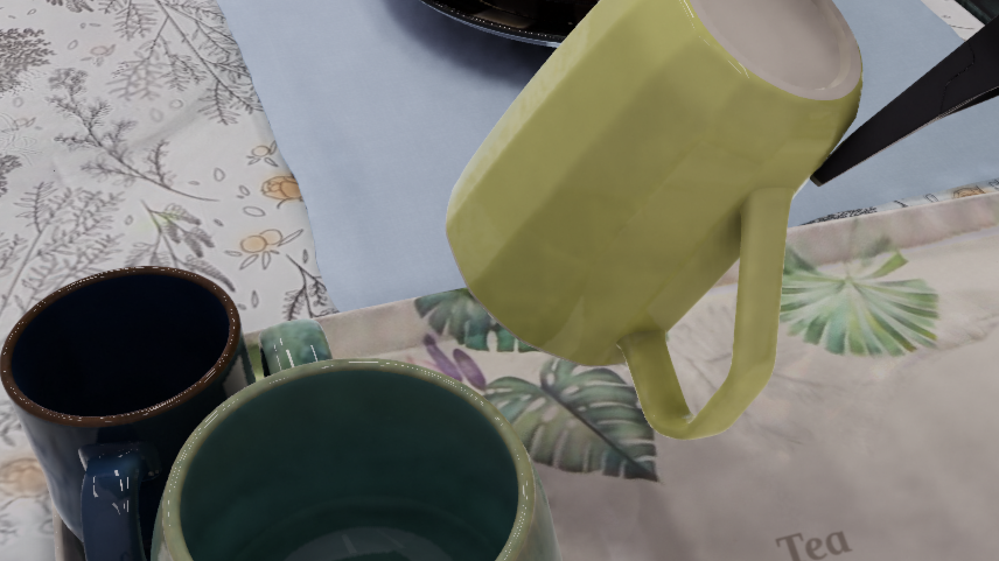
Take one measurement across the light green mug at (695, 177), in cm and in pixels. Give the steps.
Physical size ≈ 8.4 cm
Edge pixels: (537, 72), (786, 238)
Size in the image = sqrt((786 - 537)^2 + (238 - 72)^2) = 299 px
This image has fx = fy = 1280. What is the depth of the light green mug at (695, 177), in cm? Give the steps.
Distance from the camera = focal length * physical size / size in the image = 1280 * 8.4 / 299 = 36.0 cm
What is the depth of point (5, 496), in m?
0.425
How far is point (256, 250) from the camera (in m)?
0.522
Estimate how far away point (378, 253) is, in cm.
52.2
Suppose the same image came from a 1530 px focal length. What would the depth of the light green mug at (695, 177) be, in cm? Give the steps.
Distance from the camera = focal length * physical size / size in the image = 1530 * 8.4 / 299 = 43.0 cm
